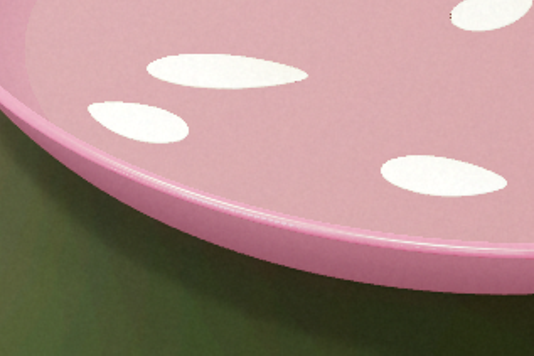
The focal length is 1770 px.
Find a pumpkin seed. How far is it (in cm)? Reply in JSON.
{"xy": [197, 75], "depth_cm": 31.4}
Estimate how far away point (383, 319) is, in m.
0.266
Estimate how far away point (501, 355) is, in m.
0.259
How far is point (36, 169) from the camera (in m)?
0.299
